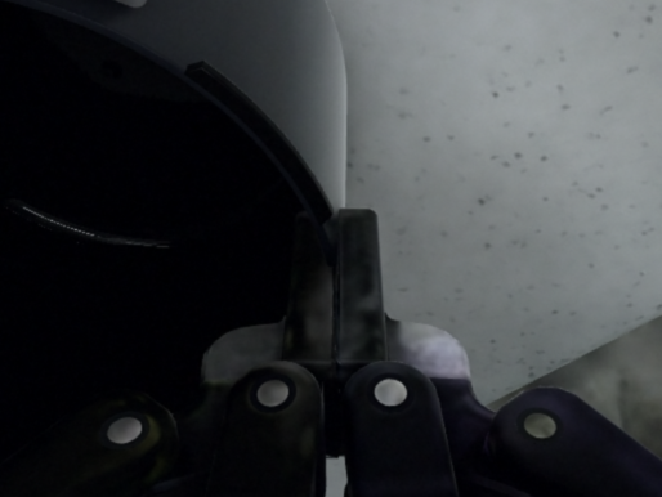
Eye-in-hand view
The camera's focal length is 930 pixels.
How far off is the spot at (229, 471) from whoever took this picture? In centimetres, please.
Close to 11.1 centimetres.

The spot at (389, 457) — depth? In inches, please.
Close to 4.4 inches.

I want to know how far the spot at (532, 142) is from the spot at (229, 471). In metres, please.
Around 0.171 metres.

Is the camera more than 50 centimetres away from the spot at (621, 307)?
no

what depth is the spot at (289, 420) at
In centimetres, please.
Looks like 11.7 centimetres.

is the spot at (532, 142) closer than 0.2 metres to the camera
no

